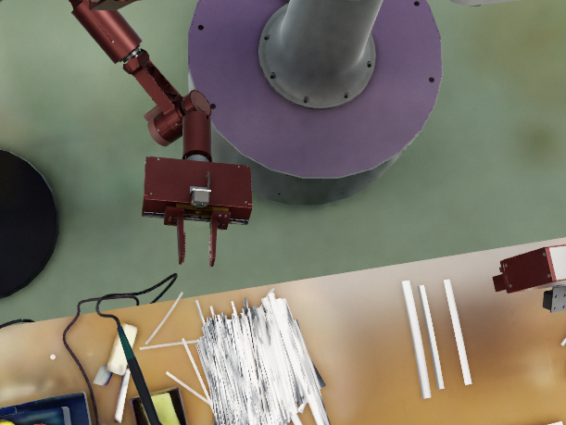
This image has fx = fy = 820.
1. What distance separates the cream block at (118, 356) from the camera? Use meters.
1.18 meters
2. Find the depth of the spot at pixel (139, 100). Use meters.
2.04 meters
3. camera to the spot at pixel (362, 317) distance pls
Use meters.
1.24 meters
